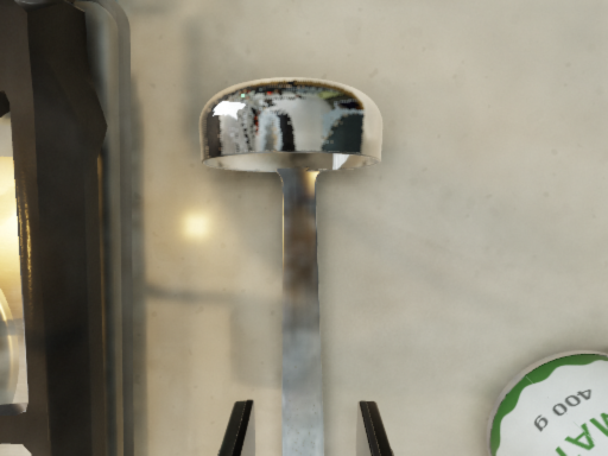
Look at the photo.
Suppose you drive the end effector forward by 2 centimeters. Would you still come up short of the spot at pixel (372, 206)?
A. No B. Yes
B
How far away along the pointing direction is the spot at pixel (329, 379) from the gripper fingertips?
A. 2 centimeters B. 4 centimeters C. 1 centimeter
B
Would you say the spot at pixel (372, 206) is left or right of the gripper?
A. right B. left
A
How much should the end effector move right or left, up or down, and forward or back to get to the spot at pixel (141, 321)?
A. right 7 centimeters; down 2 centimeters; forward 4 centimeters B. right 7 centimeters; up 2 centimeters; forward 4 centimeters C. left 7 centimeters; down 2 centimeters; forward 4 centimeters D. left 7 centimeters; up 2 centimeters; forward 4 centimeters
D
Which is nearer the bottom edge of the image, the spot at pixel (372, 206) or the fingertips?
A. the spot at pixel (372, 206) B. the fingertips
B
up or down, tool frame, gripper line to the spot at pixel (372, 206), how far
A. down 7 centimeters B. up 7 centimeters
B
